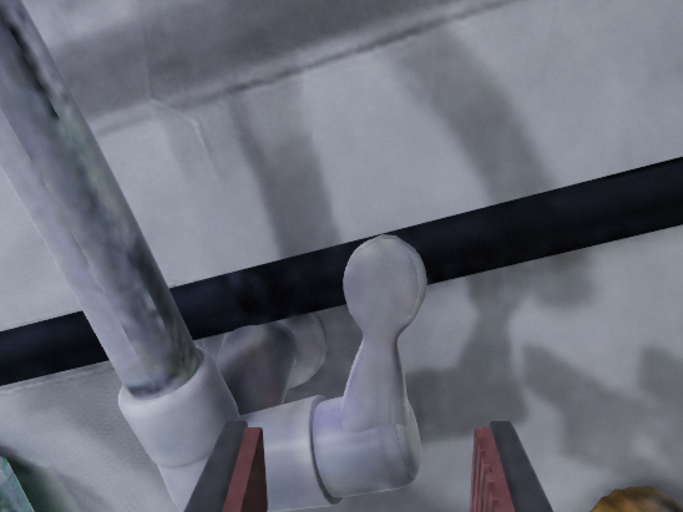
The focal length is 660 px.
Question: is the white faucet handle located at (389, 447) closer than 8 cm to the camera
Yes or no?
Answer: no

Question: Please give distance of the point at (337, 277) from the white faucet handle located at (389, 447).
Answer: The actual distance between the point at (337, 277) and the white faucet handle located at (389, 447) is close to 7.9 cm.

Question: How far does the point at (239, 474) lie from the point of view of this shot?
Answer: The point at (239, 474) has a depth from the camera of 11.2 cm.

Question: For the point at (337, 277) and the point at (514, 470), which is farther from the camera?
Answer: Of the point at (337, 277) and the point at (514, 470), the one farther from the camera is the point at (337, 277).

Question: Along the viewing direction, how far away is the point at (530, 253)?
Answer: The point at (530, 253) is at a depth of 24.0 cm.

Question: Tell me the distance from the viewpoint to the point at (532, 500).
Answer: The camera sees the point at (532, 500) at a depth of 10.4 cm.

Question: How far back from the lens is the point at (249, 465)?
Answer: Looking through the camera, the point at (249, 465) is about 11.4 cm away.

